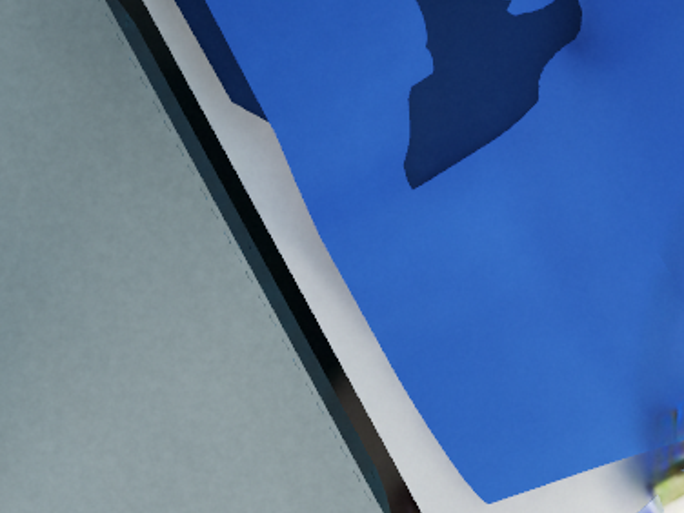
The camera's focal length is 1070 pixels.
Between pixel [42, 375] and pixel [271, 113], what's closest to the camera?

Pixel [271, 113].

Which of these is closer to the viewer: pixel [432, 368] or pixel [8, 168]?

Pixel [432, 368].

Which is the more faraway one, pixel [433, 422] or pixel [663, 68]?

Pixel [433, 422].

the depth at pixel [84, 135]? Measure in millimetres.

About 597 millimeters.

Based on this photo, what's the distance between pixel [42, 375] and pixel [271, 113]? Measure in millimetres.

About 454 millimeters.

